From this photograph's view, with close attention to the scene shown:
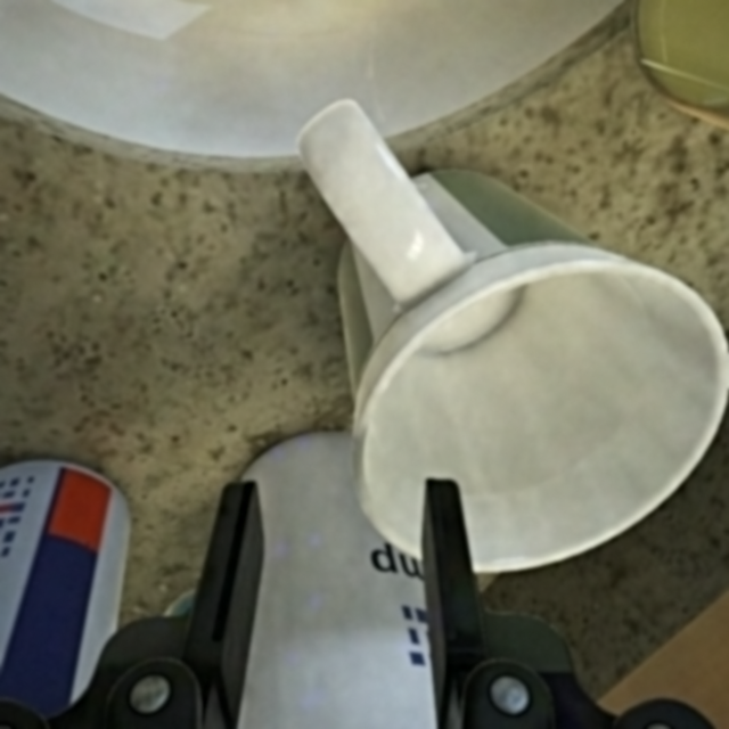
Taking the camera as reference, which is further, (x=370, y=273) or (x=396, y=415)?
(x=396, y=415)

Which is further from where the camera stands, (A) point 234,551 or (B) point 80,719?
(A) point 234,551

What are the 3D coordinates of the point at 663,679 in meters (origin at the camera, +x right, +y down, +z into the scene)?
(0.114, 0.120, 0.252)

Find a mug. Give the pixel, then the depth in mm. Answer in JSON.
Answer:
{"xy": [480, 319], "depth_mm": 247}

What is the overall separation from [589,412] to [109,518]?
7.10 inches

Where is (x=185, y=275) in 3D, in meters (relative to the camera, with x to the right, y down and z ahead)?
(-0.062, -0.031, 0.227)

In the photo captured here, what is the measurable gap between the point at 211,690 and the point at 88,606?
5.71 inches

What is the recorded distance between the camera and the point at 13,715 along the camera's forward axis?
0.09 m

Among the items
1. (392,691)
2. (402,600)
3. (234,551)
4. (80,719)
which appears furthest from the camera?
(402,600)

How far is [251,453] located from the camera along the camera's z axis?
0.904 ft

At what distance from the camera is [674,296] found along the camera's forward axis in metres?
0.14

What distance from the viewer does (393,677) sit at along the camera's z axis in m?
0.18

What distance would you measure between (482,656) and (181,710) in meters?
0.04

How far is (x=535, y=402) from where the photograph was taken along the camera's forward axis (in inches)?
8.59

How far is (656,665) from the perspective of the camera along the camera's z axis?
25.7cm

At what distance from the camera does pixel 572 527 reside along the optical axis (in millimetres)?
187

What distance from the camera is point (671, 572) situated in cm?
26.5

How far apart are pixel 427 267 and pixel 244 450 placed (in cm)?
15.9
